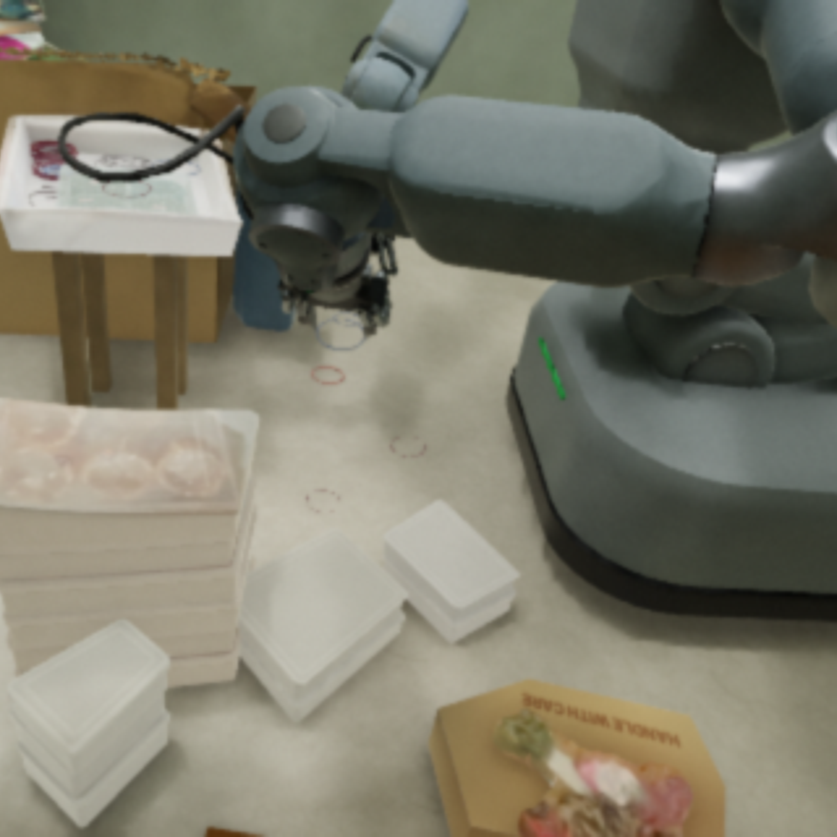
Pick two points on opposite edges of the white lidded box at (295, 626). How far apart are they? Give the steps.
Physical size ≈ 17.6 cm
Edge pixels: (251, 667), (371, 559)
Apparent size = √((371 - 251)² + (667 - 559)²) = 161 px
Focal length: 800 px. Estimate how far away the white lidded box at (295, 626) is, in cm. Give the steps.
Depth = focal length · physical size / apparent size = 800 · 17.6 / 161 = 87.5 cm
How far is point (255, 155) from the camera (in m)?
0.470
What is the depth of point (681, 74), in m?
0.753
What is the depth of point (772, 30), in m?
0.579
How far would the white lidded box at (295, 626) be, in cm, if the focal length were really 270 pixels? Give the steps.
Depth = focal length · physical size / apparent size = 270 · 17.6 / 161 = 29.5 cm
